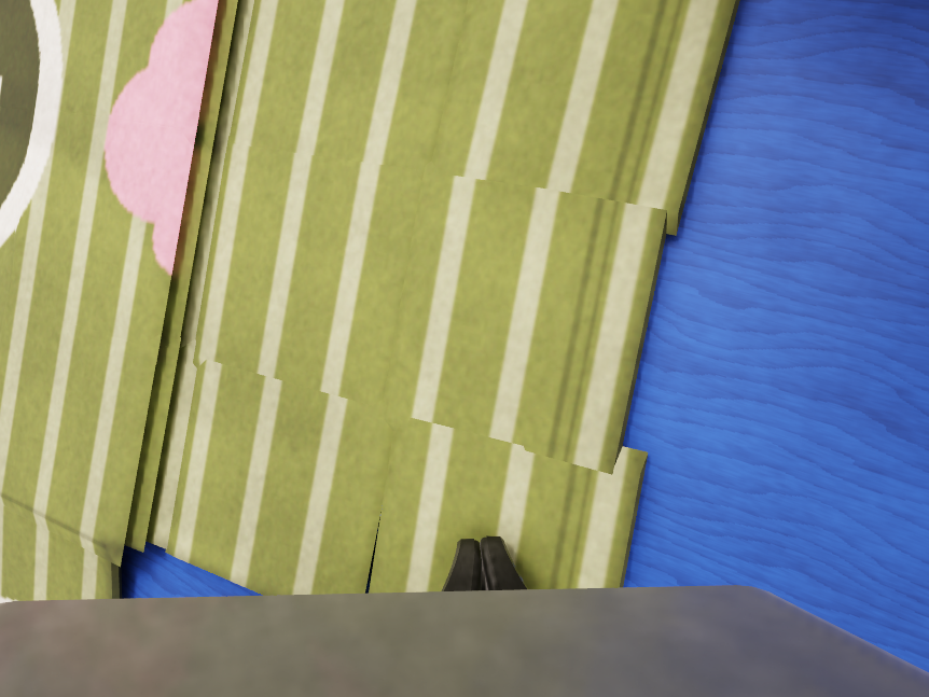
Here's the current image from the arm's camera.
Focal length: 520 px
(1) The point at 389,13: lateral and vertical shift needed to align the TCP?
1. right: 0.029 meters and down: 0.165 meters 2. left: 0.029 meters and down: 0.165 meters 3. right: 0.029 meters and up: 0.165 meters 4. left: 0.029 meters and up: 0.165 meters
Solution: 4.
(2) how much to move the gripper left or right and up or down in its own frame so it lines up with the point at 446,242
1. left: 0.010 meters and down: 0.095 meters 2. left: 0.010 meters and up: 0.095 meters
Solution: 2.
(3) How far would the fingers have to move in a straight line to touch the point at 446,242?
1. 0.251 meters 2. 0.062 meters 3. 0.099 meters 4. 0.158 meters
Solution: 3.
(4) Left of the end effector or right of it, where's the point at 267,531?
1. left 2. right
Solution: 1.
